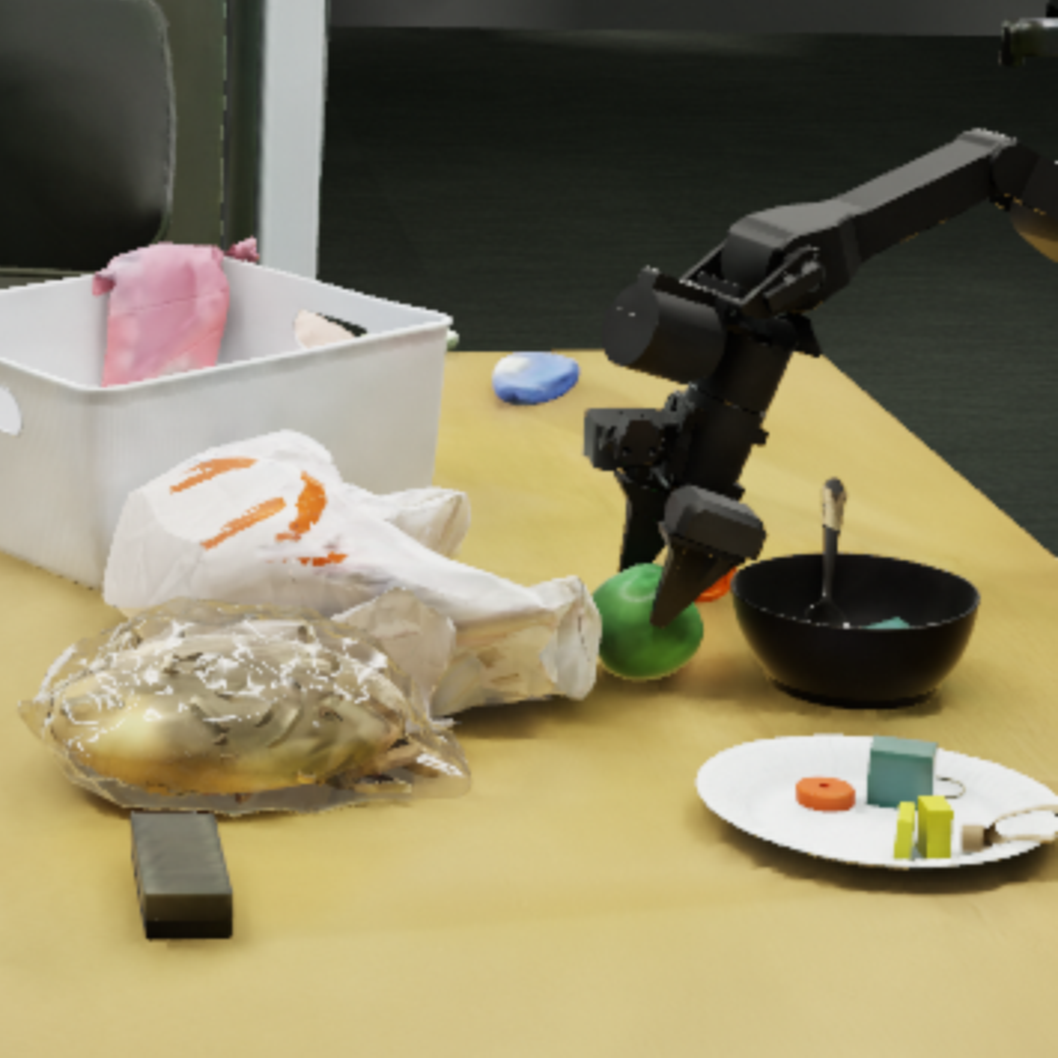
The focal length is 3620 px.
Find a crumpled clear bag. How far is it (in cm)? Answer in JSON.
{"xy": [201, 710], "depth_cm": 219.2}
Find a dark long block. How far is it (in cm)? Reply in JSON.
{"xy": [183, 850], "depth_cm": 209.2}
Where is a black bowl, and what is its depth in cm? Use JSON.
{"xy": [853, 654], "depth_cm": 241.0}
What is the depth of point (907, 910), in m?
2.114
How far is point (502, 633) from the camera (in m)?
2.346
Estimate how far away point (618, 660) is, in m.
2.466
